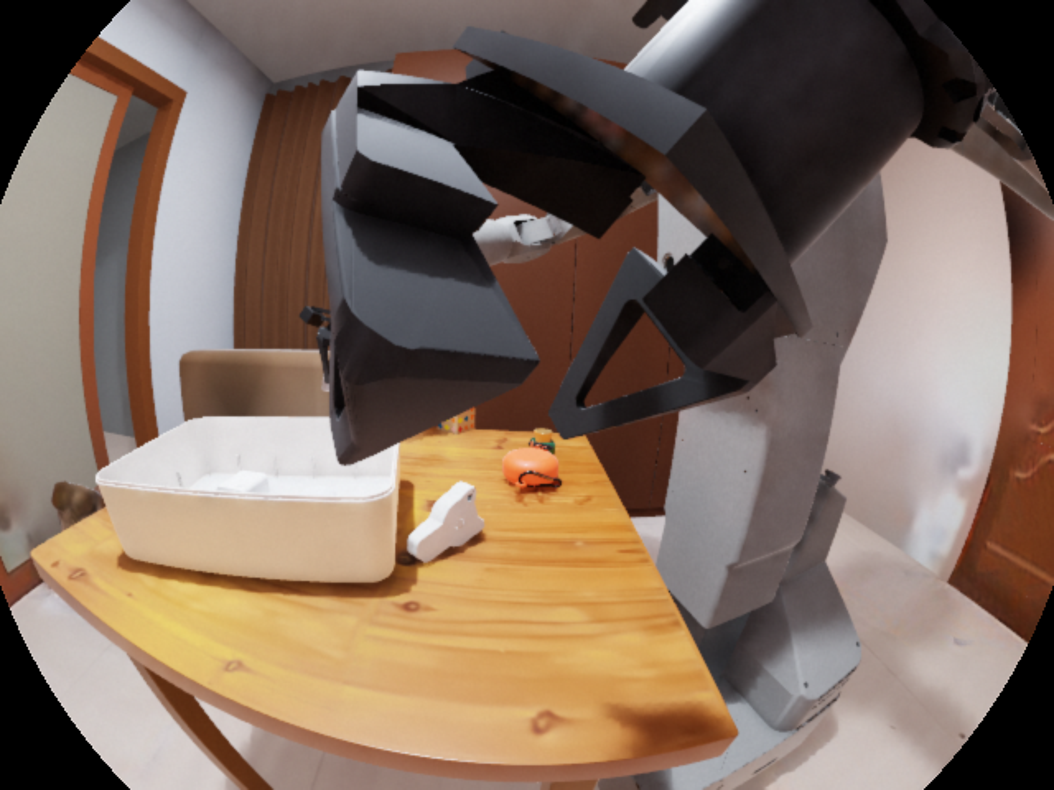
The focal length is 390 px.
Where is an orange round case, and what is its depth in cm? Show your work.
Location: (540, 464)
Edges: (502, 463), (558, 465)
Apparent span = √((558 - 502)² + (465 - 463)²) = 56 px
Physical span ≈ 7.6 cm
Depth = focal length × physical span / apparent span = 390 × 7.6 / 56 = 52.9 cm
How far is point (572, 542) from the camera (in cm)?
38.2
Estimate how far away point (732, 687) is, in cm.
53.2
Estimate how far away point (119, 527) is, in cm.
19.9
